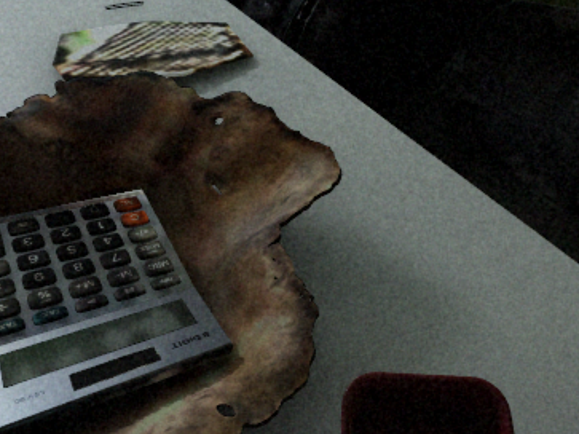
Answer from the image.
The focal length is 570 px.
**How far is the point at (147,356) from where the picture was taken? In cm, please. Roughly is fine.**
Approximately 27 centimeters.

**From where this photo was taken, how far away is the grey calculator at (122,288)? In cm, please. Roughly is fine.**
Estimated at 31 centimeters.

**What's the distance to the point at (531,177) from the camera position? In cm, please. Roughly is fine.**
Maybe 76 centimeters.

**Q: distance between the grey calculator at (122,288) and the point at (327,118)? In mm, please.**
Roughly 250 millimeters.

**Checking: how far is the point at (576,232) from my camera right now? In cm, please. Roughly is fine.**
It's roughly 69 centimeters from the lens.

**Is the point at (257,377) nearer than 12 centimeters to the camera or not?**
no

